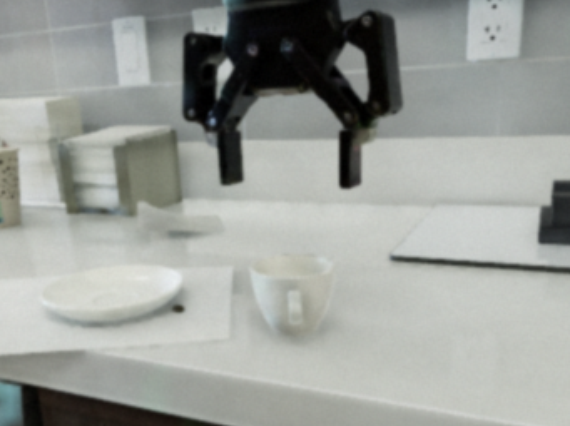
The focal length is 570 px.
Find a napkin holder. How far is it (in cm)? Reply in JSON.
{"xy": [147, 172], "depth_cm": 91.7}
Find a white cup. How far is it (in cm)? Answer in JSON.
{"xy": [301, 281], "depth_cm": 38.9}
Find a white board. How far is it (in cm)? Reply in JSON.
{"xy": [472, 238], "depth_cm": 64.6}
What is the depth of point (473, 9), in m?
0.779
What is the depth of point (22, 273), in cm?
61.3
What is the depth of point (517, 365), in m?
0.358
